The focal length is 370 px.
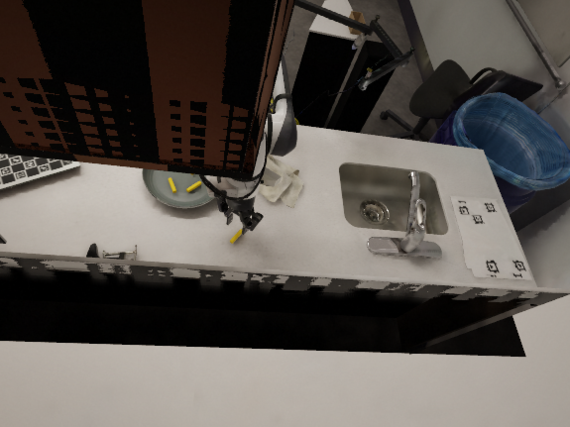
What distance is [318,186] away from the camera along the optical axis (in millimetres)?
1250

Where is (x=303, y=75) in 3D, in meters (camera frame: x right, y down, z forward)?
(0.108, -0.805, 2.164)

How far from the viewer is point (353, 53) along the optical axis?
206.4 centimetres

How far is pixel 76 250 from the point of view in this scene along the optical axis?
966 mm

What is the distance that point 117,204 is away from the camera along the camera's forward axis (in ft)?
3.47

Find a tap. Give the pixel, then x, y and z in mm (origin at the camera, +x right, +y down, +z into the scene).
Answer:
[414, 185], at (400, -86, 1155)

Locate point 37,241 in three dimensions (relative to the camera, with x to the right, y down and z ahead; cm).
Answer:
(-65.3, 7.3, 95.5)

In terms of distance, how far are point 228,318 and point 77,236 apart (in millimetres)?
989

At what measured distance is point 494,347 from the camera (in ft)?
6.74

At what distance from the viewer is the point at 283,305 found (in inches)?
70.36

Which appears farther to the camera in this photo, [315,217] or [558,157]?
[558,157]

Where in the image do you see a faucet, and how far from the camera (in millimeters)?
(386,242), 1174 millimeters

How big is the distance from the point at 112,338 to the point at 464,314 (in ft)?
4.97

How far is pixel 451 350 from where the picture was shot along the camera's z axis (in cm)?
199.0

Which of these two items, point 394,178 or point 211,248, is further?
point 394,178

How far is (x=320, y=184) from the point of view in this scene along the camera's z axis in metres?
1.26

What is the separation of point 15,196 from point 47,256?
0.949 feet

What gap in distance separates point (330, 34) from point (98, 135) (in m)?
1.74

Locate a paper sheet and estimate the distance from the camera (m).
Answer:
(484, 228), 1.310 m

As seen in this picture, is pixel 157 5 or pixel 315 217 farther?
pixel 315 217
